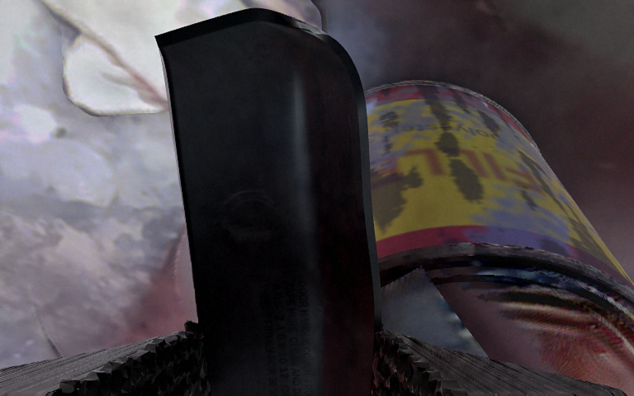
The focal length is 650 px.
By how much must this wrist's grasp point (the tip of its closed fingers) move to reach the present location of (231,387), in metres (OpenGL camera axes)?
(-0.013, -0.008, -0.004)

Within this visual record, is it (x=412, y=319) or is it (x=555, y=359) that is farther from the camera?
(x=555, y=359)

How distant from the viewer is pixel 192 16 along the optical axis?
342 millimetres

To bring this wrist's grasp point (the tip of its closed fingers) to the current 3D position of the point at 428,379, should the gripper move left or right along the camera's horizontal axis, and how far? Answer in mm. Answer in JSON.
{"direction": "right", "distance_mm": 20}

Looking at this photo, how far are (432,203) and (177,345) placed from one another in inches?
5.50

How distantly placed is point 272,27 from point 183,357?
6.3 cm

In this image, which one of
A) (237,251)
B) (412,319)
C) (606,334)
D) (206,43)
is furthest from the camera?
(606,334)

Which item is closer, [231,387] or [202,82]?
[202,82]

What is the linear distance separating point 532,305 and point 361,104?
146 mm

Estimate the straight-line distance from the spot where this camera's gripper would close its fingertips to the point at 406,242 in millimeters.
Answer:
83

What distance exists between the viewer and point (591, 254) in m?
0.228

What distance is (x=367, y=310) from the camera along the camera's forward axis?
127 millimetres

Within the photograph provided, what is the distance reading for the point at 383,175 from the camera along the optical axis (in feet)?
0.887

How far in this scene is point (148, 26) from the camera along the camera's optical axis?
1.137 ft

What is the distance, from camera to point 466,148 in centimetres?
28.7

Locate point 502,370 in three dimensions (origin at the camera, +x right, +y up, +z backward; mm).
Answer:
(24, -22, -85)

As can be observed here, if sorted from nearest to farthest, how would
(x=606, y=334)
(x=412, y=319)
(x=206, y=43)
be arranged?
(x=206, y=43)
(x=412, y=319)
(x=606, y=334)

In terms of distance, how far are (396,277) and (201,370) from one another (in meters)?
0.088

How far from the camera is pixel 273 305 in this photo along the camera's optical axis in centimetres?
14.0

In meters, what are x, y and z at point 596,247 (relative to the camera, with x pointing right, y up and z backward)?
(0.104, -0.018, -0.242)

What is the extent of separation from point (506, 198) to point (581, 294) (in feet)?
0.156

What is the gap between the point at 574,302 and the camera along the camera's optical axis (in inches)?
8.68

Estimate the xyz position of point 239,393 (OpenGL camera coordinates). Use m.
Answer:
(-0.018, -0.045, -0.151)

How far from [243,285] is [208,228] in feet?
0.056

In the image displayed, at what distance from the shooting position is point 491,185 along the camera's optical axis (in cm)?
25.4

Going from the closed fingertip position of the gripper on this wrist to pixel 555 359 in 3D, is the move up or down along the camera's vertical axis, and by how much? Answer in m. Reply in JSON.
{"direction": "down", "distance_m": 0.022}

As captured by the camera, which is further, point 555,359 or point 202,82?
point 555,359
